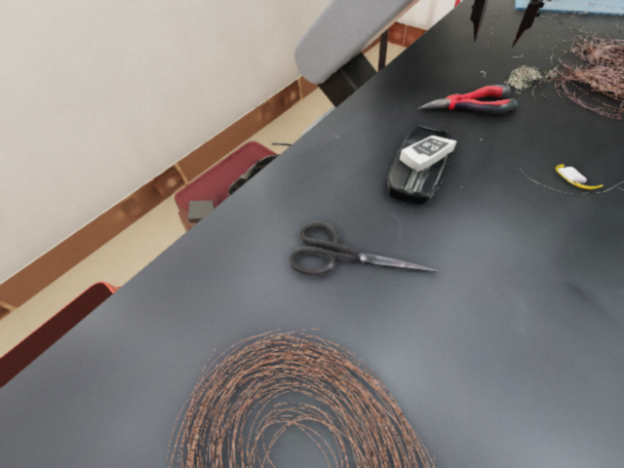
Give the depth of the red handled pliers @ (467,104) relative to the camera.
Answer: 43.1 centimetres.
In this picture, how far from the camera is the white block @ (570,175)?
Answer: 35.5 centimetres.
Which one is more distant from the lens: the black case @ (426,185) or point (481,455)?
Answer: The black case @ (426,185).
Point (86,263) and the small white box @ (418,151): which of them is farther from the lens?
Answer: Point (86,263).
